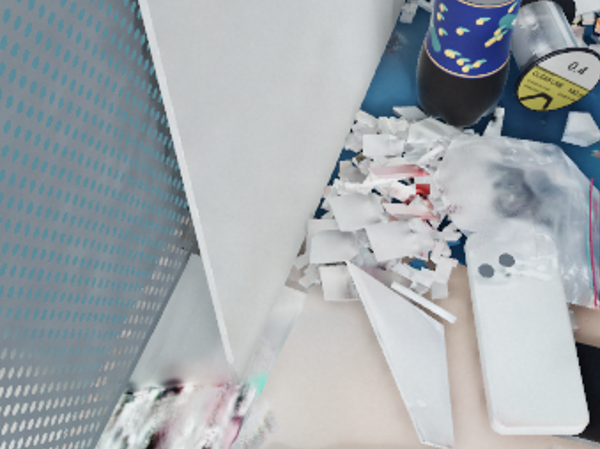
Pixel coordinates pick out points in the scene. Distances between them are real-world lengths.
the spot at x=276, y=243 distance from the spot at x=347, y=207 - 7 cm.
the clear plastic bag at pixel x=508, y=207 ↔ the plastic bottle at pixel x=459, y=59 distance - 11 cm.
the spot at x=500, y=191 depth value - 84 cm.
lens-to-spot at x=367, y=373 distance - 79 cm.
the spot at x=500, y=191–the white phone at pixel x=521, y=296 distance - 8 cm.
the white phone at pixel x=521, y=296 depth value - 80 cm.
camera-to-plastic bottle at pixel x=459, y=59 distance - 84 cm.
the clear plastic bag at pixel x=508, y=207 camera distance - 84 cm.
